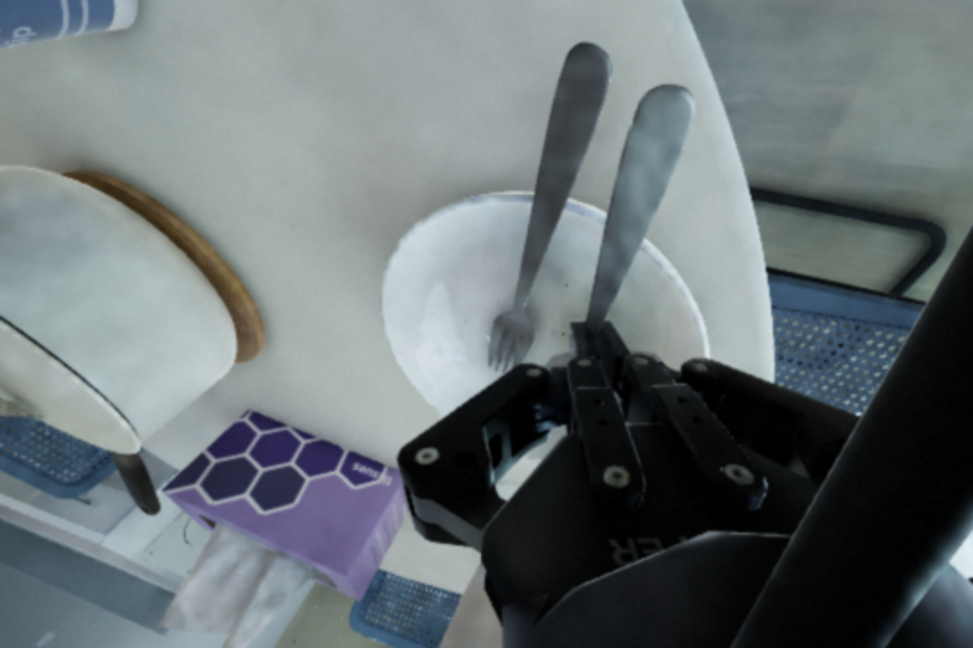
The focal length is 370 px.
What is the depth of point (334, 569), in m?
0.386
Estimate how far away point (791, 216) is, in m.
0.824
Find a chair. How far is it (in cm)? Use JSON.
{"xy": [8, 459], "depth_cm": 88.1}
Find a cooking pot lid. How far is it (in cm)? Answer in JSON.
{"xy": [20, 393], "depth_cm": 27.9}
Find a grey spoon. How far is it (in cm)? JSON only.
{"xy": [638, 182], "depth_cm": 9.8}
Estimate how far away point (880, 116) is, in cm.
68.0
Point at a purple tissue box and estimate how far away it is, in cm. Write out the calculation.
Location: (245, 492)
Edge pixels: (185, 512), (367, 586)
Size in pixels = sqrt((367 - 185)^2 + (586 - 512)^2) = 196 px
Actual size ≈ 23.0 cm
Depth = focal length * actual size / size in pixels = 370 * 23.0 / 196 = 43.4 cm
